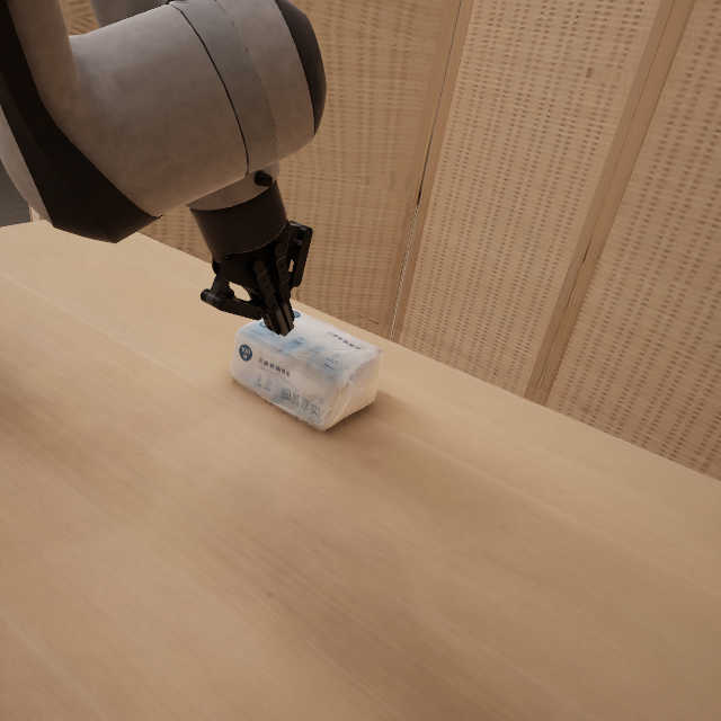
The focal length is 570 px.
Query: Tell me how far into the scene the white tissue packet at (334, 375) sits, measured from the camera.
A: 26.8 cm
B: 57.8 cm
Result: B
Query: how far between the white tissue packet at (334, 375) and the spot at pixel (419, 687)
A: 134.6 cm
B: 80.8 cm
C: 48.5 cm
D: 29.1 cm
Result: D
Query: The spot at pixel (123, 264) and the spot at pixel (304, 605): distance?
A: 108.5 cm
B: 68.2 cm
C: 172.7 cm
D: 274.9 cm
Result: B
